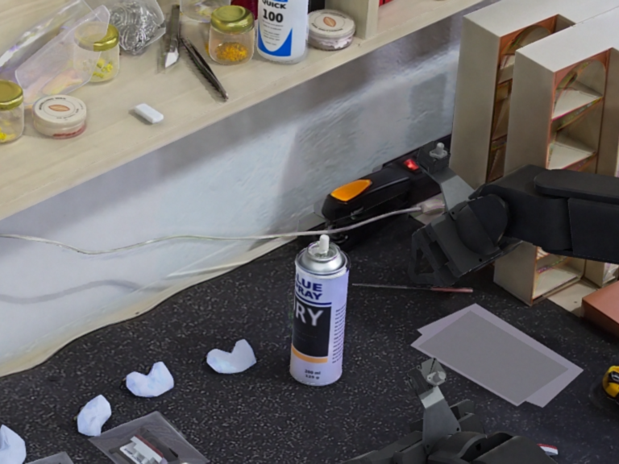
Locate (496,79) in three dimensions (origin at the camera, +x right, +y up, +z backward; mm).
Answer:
(196, 160, -3290)

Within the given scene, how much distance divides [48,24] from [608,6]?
0.624m

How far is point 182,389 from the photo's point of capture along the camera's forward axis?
10.559ft

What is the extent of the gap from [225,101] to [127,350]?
34.8cm

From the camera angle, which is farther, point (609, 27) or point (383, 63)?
point (383, 63)

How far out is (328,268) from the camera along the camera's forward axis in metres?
3.160

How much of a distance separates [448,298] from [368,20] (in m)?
0.372

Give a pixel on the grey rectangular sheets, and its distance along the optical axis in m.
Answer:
(519,376), 3.262 m

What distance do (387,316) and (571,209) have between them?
11.32 inches

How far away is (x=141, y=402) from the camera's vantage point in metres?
3.197

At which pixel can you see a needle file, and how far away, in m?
[438, 287], 3.386 m

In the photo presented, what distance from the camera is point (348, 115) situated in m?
3.522

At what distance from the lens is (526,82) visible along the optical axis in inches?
128.00

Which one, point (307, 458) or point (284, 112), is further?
point (284, 112)

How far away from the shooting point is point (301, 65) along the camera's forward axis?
311.6 centimetres

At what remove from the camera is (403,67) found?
3.555 metres

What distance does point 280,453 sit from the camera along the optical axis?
10.299 feet

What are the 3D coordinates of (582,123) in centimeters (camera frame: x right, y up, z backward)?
(29.0, 11.5, -333.1)
